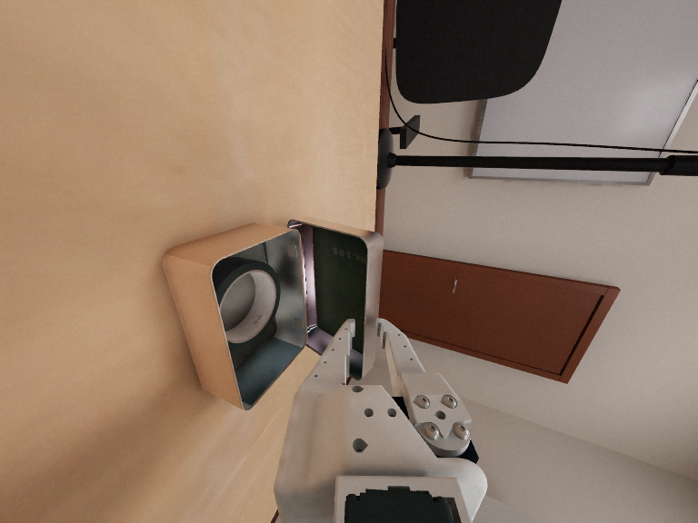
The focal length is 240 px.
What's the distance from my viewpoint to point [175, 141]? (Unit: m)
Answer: Its depth is about 0.126 metres.
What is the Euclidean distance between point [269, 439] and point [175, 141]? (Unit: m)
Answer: It comes to 0.288 metres.
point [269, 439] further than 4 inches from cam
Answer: yes
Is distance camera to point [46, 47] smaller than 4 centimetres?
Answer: no
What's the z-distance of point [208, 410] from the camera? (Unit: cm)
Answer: Roughly 17.6 centimetres from the viewpoint.
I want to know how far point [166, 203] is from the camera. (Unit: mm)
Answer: 127 millimetres from the camera.
